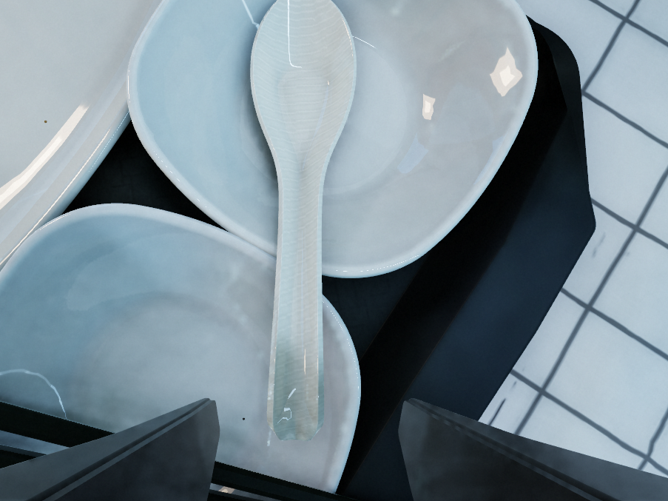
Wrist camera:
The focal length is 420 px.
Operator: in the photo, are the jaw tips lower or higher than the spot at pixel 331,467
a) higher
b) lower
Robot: a
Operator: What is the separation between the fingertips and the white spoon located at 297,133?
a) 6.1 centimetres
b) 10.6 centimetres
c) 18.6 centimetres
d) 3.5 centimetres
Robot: b
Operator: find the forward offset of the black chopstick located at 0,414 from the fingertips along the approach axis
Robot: 1.8 centimetres.
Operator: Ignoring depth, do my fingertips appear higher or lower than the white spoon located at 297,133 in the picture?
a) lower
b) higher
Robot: a
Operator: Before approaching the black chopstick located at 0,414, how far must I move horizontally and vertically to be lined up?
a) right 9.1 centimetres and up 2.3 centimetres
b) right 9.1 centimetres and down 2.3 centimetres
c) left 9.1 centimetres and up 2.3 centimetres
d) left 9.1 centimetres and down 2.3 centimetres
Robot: d
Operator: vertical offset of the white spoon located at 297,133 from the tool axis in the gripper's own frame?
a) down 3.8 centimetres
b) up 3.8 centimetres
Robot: b
